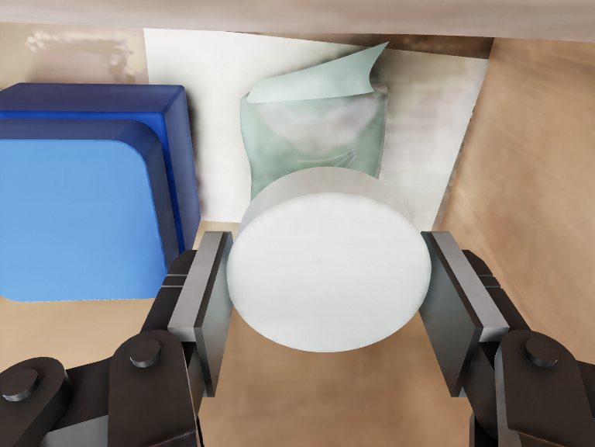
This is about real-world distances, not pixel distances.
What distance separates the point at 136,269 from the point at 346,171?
8.0 cm

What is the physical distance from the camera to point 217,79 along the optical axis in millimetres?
154

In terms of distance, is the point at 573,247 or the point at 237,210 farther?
the point at 237,210

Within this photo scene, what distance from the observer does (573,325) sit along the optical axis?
113 millimetres

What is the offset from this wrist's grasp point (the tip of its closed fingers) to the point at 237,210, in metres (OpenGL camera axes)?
(-0.038, 0.018, -0.080)

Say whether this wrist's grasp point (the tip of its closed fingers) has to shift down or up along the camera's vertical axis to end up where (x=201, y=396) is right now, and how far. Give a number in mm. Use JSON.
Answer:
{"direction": "down", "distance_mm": 24}

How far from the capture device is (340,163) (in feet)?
0.523

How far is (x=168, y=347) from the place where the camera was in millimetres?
68

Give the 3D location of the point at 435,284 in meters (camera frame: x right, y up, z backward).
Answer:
(0.034, -0.015, -0.095)

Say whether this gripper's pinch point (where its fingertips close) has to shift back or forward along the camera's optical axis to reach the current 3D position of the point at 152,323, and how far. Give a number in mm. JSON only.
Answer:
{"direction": "back", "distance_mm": 28}

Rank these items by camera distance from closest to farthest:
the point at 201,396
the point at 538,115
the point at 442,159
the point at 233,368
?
the point at 201,396 < the point at 538,115 < the point at 233,368 < the point at 442,159

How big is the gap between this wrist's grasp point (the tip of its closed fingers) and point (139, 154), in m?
0.062

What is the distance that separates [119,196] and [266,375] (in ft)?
0.276

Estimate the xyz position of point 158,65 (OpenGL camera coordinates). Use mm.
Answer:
(-55, 62, -150)

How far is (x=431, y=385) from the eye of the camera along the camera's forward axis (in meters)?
0.144

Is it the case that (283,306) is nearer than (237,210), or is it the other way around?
(283,306)

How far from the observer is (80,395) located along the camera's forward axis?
0.065m

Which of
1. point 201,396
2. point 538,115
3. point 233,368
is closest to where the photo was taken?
point 201,396

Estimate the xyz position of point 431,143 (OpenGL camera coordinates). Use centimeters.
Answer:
(6.2, 3.7, -17.5)

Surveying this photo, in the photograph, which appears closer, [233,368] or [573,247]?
[573,247]

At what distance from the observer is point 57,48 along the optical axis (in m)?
0.146

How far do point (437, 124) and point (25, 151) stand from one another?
6.08 inches

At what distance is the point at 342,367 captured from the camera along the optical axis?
14.9 centimetres

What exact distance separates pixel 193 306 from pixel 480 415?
0.200ft

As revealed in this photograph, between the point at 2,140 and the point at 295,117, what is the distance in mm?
95

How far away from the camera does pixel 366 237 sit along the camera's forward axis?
9.0 cm

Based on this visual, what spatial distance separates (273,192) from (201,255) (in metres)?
0.024
